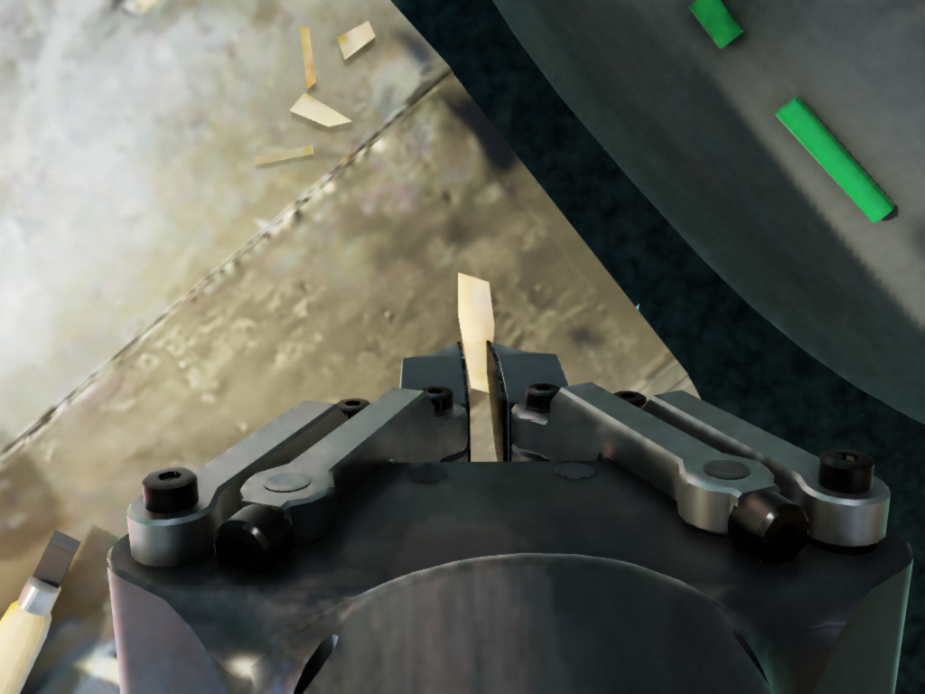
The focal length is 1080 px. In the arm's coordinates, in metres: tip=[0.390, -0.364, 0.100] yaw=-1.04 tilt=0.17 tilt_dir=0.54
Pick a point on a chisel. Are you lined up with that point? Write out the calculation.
Chisel: at (15, 643)
Spot straight below the gripper: (467, 330)
Offset right in the image ≈ -0.115 m
Offset up in the image ≈ -0.076 m
Image right, in the arm's axes = (cos(yaw), sin(yaw)) = (cos(-1.04), sin(-1.04)) = (0.506, -0.862)
Image up, in the arm's axes = (-sin(yaw), cos(yaw)) = (0.862, 0.506)
Move = offset right × image right + offset up × image up = -0.115 × (0.506, -0.862) + (-0.076) × (0.862, 0.506) = (-0.124, 0.061) m
Target = tip + move = (0.390, -0.364) + (-0.124, 0.061) = (0.266, -0.303) m
Distance to move = √((-0.124)² + 0.061²) = 0.138 m
Lined up (within 0.02 m)? 0.138 ≥ 0.02, so no
